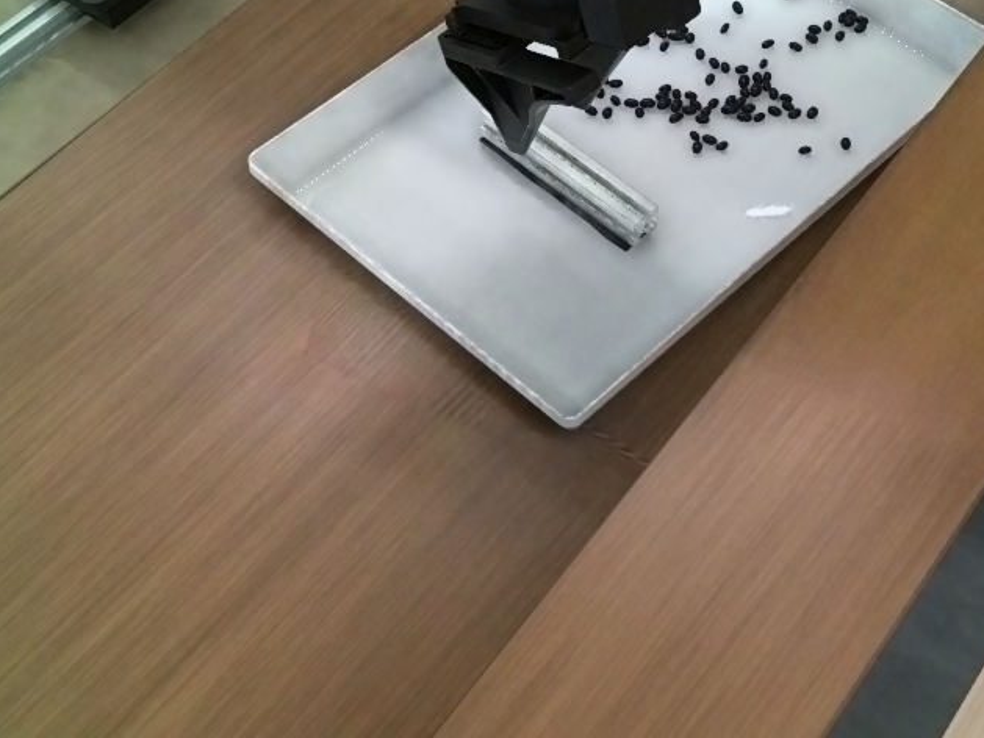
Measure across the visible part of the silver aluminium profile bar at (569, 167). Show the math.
True size ~ 3.2 cm
Opposite edges: (550, 194), (581, 151)
Size in pixels = sqrt((581 - 550)**2 + (194 - 151)**2) = 53 px
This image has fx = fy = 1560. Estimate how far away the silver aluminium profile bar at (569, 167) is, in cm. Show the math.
Distance = focal length * true size / size in pixels = 1560 * 3.2 / 53 = 94.2 cm
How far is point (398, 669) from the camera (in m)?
0.73
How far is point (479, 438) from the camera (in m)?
0.81
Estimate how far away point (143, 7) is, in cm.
102.5
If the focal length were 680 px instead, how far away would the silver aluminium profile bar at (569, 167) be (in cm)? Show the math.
Distance = focal length * true size / size in pixels = 680 * 3.2 / 53 = 41.1 cm
